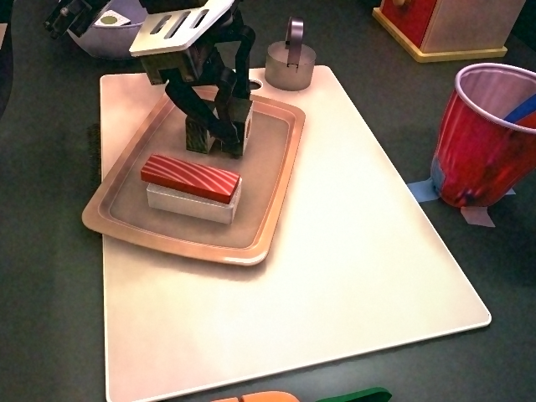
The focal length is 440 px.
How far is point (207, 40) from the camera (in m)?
0.315
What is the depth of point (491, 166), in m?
0.362
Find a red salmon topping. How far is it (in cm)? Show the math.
Position in the image: (188, 176)
Opposite edges: (143, 167), (236, 189)
Span in pixels = √((236 − 143)² + (189 − 167)²) = 96 px
Real span ≈ 7.7 cm
Depth = focal length × real span ÷ span in pixels = 440 × 7.7 ÷ 96 = 35.3 cm
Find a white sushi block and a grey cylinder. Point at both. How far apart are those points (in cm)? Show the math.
White sushi block: pixel (199, 203), depth ≈ 35.2 cm
Grey cylinder: pixel (296, 59), depth ≈ 48.7 cm
Offset across the image ≈ 17.8 cm
Depth offset = 48.7 − 35.2 = 13.5 cm
Straight-line distance = √(offset across the image² + depth offset²) = √(17.8² + 13.5²) = 22.3 cm
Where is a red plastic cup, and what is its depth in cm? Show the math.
Position in the image: (497, 158)
Opposite edges: (457, 206), (520, 67)
Span in pixels = √((520 − 457)² + (206 − 67)²) = 153 px
Real span ≈ 13.3 cm
Depth = focal length × real span ÷ span in pixels = 440 × 13.3 ÷ 153 = 38.2 cm
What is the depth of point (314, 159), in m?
0.436
